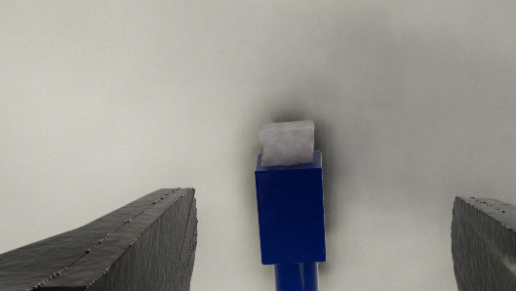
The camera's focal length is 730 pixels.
Question: What is the forward (approach-axis) distance from the jaw tips to the blue pen cap in mm? Tell me briefly.
Answer: 25 mm ahead.

Question: Estimate how much forward motion is left before the fingertips draw level with point (60, 154). Measure in mm. Tell me briefly.
Answer: I'd say 31 mm.

Question: Tell me the along-axis distance from the gripper's tips to point (513, 51). Measure in mm. Tell me briefly.
Answer: About 43 mm along the axis.

Question: Work out how far left or right point (60, 154) is from the claw. Measure in mm. Tell me briefly.
Answer: Around 58 mm to the left.

Question: right of the claw: point (513, 51)?
Answer: Yes.

Question: Looking at the image, how far left or right of the fingertips is the blue pen cap in mm? Tell me briefly.
Answer: For the blue pen cap: 8 mm to the left.

